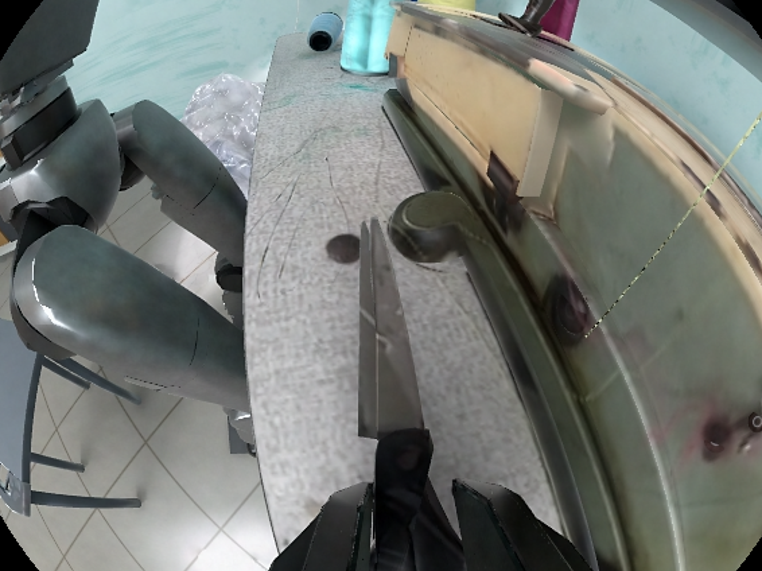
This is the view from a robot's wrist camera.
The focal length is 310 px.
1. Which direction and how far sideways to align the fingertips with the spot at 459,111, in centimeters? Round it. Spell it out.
three centimetres right
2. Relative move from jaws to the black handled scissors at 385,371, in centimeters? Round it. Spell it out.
one centimetre left, then three centimetres up, then one centimetre forward
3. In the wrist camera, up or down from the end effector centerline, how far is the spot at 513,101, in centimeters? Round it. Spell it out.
thirteen centimetres up
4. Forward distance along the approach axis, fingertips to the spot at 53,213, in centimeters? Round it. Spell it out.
six centimetres
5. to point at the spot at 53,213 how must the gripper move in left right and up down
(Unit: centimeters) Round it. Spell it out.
twenty-nine centimetres left, then twelve centimetres up
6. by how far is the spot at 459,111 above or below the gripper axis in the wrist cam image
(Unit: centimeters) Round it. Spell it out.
fourteen centimetres up
